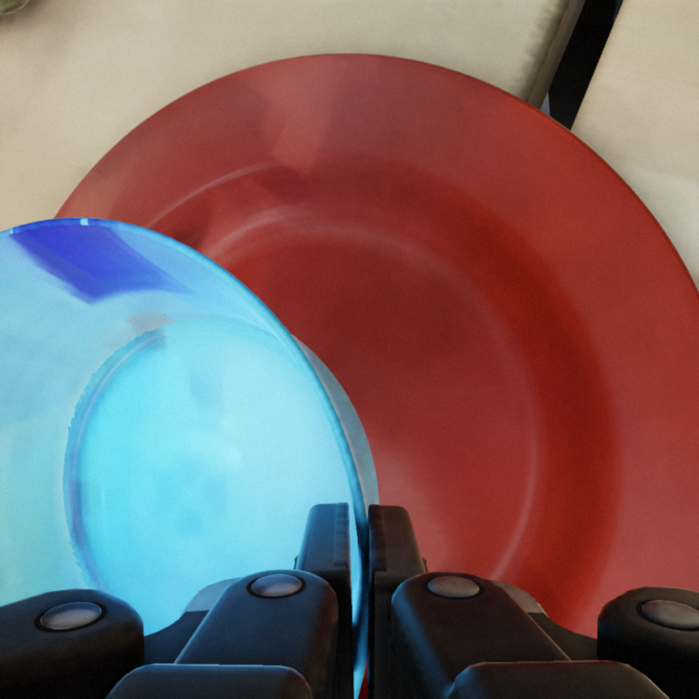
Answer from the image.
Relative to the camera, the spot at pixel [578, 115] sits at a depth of 7.9 inches.
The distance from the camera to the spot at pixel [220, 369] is 6.0 inches.
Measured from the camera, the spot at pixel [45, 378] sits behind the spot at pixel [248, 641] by 4.1 inches.
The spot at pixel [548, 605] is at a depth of 7.4 inches.
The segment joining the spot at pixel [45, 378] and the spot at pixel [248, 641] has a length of 5.0 inches.
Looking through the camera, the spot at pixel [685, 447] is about 6.5 inches away.
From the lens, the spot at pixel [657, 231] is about 6.5 inches away.
